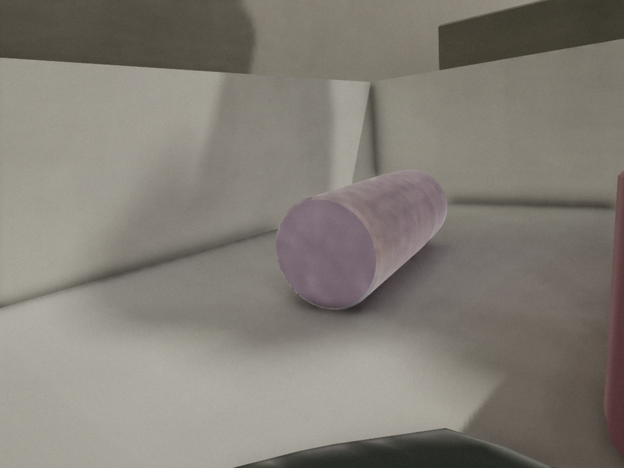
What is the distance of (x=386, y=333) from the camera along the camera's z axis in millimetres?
128

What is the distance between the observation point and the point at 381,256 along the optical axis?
0.137 m

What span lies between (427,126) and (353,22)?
0.190m

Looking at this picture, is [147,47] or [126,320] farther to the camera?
[147,47]

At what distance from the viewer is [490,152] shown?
309mm

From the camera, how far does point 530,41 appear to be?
42.5 centimetres

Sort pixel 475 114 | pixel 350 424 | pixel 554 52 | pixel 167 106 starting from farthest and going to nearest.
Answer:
pixel 475 114 > pixel 554 52 > pixel 167 106 > pixel 350 424

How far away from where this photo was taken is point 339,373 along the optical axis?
10.8 cm

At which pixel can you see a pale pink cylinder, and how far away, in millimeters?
(361, 233), 136 millimeters

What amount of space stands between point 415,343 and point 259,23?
0.317 m

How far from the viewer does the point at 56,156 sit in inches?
7.45

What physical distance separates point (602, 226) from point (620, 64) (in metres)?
0.100

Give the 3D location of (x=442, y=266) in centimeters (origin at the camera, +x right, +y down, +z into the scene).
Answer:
(5.4, 1.3, 18.4)

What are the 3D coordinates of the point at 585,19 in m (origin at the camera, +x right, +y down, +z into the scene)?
(0.241, -0.189, 0.394)

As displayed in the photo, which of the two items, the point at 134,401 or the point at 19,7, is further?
the point at 19,7

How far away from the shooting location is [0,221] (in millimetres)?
176

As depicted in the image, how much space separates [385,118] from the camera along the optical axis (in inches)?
14.05

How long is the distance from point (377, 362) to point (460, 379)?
0.020 meters
